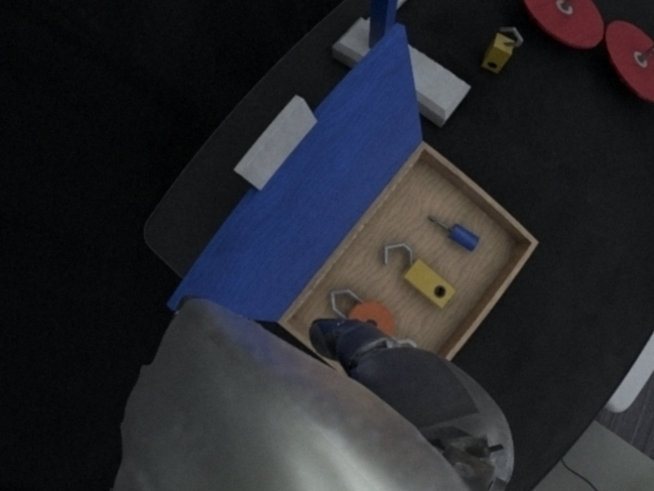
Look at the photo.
The distance between the lens and the yellow block at (x=417, y=273) is 34 cm.
Seen from the camera, the red disc at (x=579, y=31) lies at a depth of 34 cm.
Point (x=204, y=189) is farther from the camera than point (x=388, y=159) by 10 cm.
Along the camera's viewing axis, point (x=401, y=18) is 41 cm out.
The yellow block at (x=417, y=273) lies at a distance from the red disc at (x=579, y=31) of about 38 cm.
